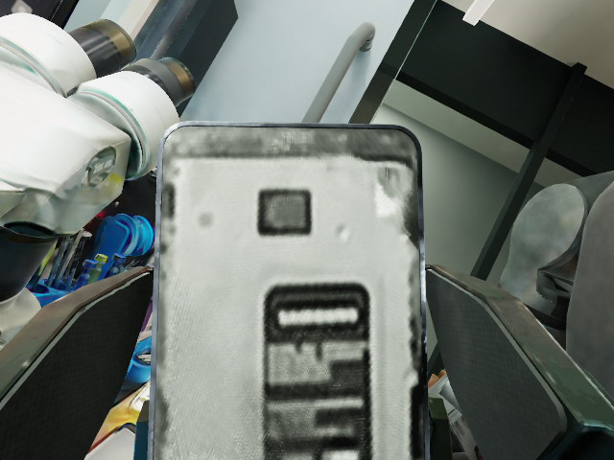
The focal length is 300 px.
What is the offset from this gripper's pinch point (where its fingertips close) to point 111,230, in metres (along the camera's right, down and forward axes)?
(-0.228, -0.012, 0.265)

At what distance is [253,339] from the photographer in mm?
82

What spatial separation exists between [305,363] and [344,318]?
16mm

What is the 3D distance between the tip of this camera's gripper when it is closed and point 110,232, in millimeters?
350

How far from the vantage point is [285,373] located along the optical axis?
8.1 centimetres

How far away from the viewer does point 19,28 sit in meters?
0.170

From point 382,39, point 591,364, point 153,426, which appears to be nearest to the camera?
point 153,426

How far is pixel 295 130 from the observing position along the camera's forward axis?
86mm

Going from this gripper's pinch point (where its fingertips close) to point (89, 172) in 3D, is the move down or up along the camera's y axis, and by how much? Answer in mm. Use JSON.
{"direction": "up", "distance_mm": 43}

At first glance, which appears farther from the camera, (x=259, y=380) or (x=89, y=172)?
(x=89, y=172)

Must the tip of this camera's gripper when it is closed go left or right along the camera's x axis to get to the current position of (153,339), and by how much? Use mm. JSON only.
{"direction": "left", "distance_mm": 36}

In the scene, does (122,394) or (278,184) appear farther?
(122,394)

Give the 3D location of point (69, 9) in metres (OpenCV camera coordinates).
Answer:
(-0.183, -0.170, 0.233)

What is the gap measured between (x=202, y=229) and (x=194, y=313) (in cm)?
2.3

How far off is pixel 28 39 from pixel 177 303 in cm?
19.5

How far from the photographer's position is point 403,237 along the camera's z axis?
0.085 meters

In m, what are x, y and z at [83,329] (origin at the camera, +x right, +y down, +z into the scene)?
(-0.046, 0.021, 0.063)

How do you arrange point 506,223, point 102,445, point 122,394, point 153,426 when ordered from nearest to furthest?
1. point 153,426
2. point 102,445
3. point 122,394
4. point 506,223

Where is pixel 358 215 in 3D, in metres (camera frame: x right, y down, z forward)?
(0.014, -0.004, 0.085)

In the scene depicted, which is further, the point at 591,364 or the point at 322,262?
the point at 591,364

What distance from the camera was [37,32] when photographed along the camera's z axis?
0.176 m

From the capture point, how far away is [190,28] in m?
0.482

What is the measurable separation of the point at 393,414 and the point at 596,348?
0.124m

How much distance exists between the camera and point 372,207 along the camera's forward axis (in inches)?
3.36

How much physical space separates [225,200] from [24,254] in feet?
0.505

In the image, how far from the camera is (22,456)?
0.049 metres

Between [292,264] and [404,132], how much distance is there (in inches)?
1.95
